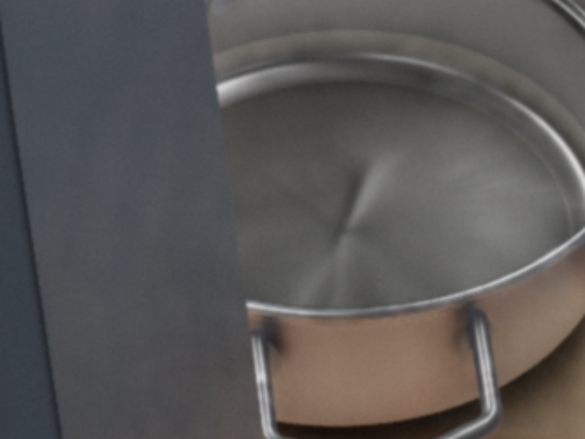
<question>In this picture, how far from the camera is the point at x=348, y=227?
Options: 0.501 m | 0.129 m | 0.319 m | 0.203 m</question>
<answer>0.501 m</answer>
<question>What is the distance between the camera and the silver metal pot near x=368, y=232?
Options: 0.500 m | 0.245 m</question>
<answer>0.500 m</answer>
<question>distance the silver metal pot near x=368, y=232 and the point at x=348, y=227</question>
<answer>0.004 m.</answer>
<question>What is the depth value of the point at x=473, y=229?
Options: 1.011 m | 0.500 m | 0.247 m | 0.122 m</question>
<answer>0.500 m</answer>
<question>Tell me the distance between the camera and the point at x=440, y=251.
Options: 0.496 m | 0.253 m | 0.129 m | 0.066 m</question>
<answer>0.496 m</answer>
